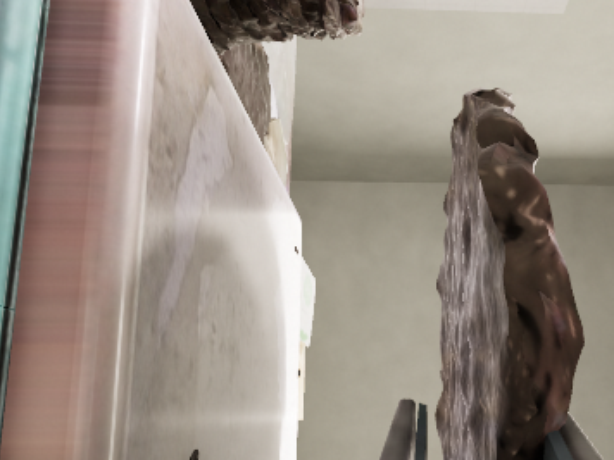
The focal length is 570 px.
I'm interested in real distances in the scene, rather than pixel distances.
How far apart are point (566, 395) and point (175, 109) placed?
0.434 ft

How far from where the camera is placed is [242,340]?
23.5cm

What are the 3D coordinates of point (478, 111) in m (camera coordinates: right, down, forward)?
(0.050, -0.033, 0.162)

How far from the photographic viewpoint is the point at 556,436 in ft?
0.334

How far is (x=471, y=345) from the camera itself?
15.5 cm

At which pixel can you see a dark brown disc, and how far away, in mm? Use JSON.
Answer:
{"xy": [504, 317], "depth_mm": 114}

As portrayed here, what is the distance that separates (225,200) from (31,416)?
0.105 m

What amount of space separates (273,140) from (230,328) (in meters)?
0.743

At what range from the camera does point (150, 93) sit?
0.542 ft

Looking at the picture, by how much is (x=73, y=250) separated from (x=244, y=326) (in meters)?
0.103

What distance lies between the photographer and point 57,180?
5.97 inches

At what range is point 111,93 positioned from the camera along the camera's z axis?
15.7 centimetres

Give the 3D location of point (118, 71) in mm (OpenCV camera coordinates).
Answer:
(-42, -36, 160)

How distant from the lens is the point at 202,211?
0.198 metres

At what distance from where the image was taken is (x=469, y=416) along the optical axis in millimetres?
153
